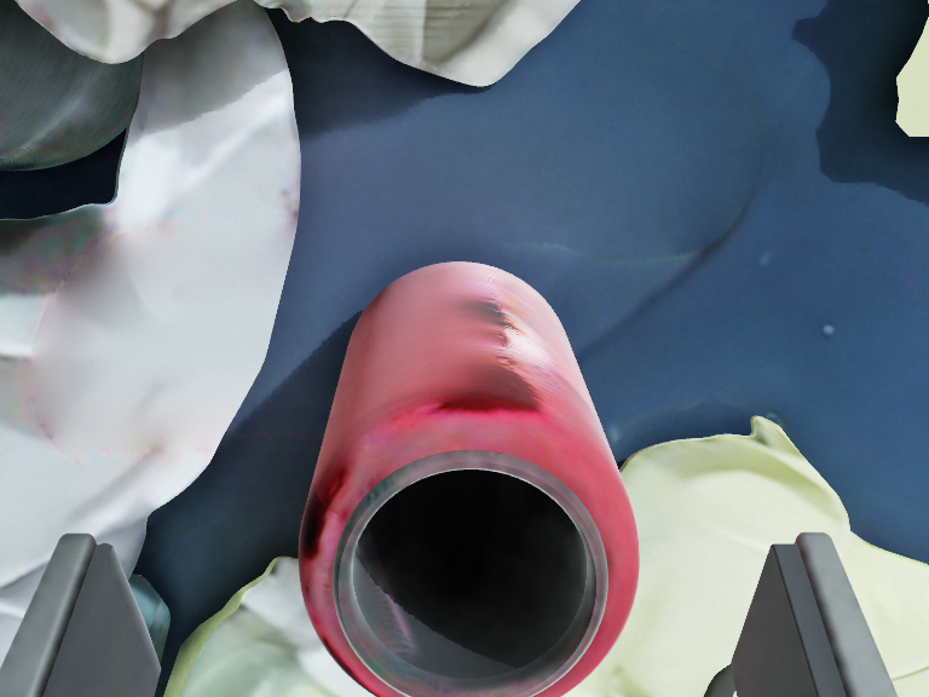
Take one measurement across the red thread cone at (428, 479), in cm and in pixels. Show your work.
Real span ~ 4.0 cm
Endpoints: (312, 479), (622, 479)
Span in the image = 622 - 312 = 310 px
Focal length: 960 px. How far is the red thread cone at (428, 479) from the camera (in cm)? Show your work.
Distance = focal length * real span / span in the image = 960 * 4.0 / 310 = 12.4 cm
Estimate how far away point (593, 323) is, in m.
0.25
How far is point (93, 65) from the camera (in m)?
0.19
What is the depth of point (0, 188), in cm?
24.4
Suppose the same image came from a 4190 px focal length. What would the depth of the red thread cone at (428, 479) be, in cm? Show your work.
Distance = focal length * real span / span in the image = 4190 * 4.0 / 310 = 54.1 cm
